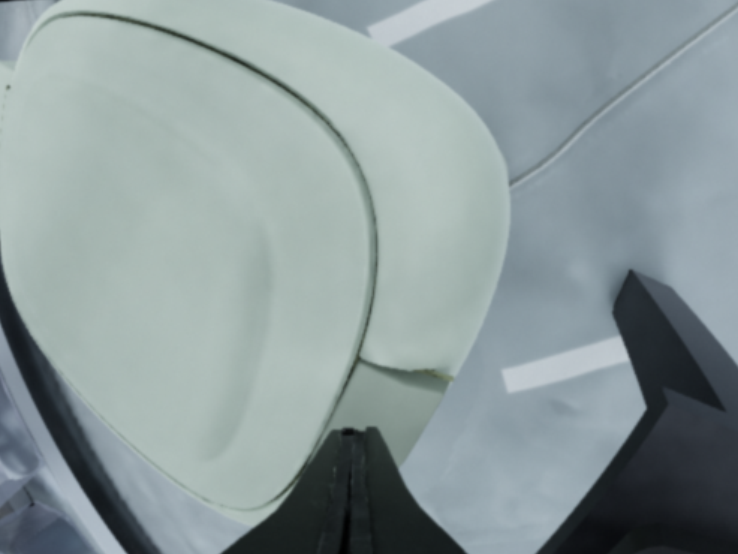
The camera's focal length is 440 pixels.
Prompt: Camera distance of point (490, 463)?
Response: 22.7 inches.

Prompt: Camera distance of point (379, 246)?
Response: 4.3 inches.

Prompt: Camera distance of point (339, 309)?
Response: 4.6 inches.

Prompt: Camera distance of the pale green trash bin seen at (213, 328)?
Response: 5.1 inches.

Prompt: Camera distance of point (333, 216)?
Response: 4.3 inches.

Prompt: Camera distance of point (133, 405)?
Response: 6.5 inches.

